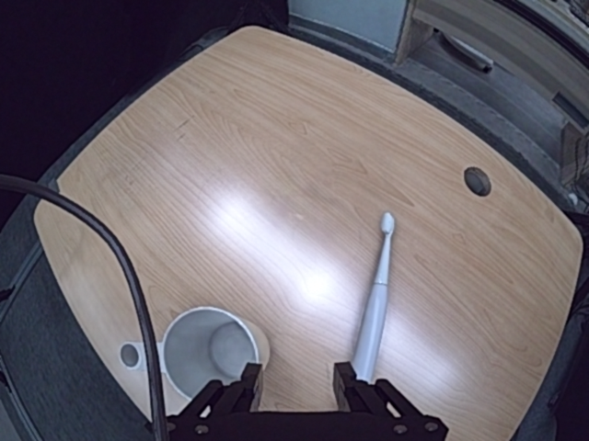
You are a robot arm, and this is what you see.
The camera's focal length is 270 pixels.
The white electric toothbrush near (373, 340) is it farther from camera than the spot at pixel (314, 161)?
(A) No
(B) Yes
(A) No
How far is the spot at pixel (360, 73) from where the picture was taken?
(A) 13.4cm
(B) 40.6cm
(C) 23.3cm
(B) 40.6cm
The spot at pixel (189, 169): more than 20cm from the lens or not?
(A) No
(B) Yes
(B) Yes
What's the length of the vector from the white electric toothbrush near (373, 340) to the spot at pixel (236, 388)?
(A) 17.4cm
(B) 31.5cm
(A) 17.4cm
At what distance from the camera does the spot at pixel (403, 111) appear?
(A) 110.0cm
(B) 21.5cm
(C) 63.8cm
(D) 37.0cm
(D) 37.0cm
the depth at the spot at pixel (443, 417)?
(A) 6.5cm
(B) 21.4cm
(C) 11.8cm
(B) 21.4cm
